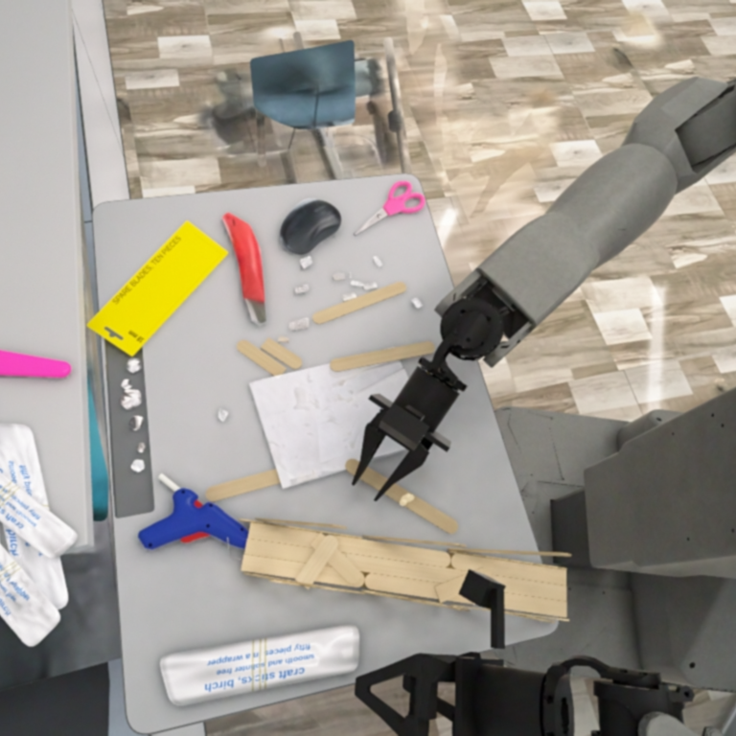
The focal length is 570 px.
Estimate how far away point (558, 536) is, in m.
1.081
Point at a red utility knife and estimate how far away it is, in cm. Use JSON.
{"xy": [246, 251], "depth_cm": 82.5}
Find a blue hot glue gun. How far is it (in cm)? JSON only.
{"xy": [192, 514], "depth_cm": 66.7}
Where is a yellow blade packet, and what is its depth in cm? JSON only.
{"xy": [186, 247], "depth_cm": 83.5}
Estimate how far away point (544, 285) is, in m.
0.611
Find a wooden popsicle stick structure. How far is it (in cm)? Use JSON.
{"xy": [446, 567], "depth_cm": 68.1}
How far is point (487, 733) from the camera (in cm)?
45.5
